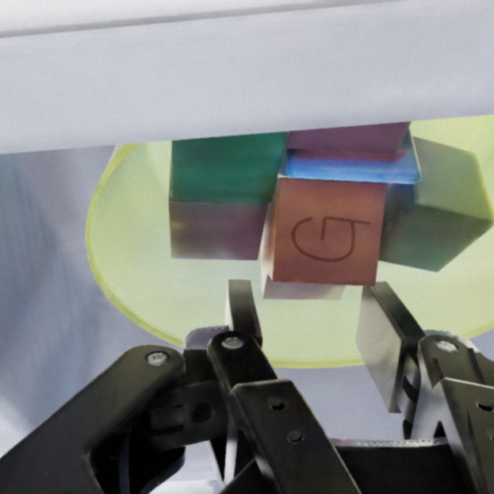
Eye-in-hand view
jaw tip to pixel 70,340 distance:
81mm
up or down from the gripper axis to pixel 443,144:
up
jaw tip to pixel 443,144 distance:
61mm
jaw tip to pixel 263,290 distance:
15mm
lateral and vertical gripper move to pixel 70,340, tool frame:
left: 76mm, down: 21mm
